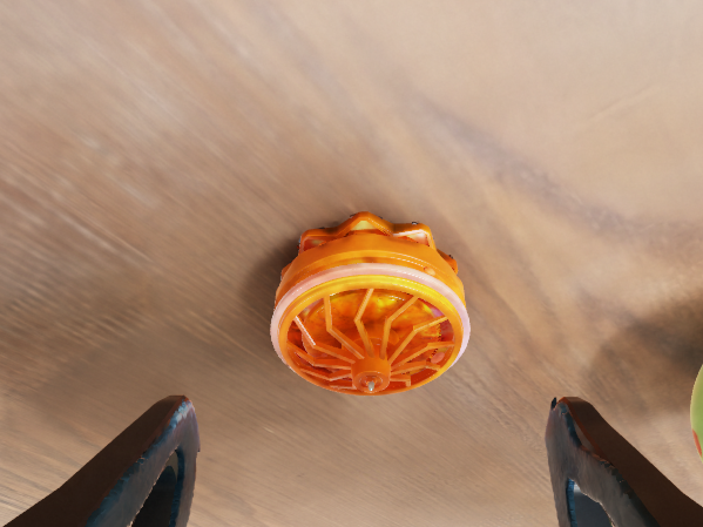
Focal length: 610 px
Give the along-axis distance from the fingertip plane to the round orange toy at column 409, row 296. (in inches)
about 1.2 inches
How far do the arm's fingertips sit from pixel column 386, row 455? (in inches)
about 5.1 inches
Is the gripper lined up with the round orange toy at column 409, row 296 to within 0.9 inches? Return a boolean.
true
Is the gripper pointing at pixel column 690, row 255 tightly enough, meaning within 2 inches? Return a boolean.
false
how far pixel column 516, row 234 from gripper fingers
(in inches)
about 2.6 inches
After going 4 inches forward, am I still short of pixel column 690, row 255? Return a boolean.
false
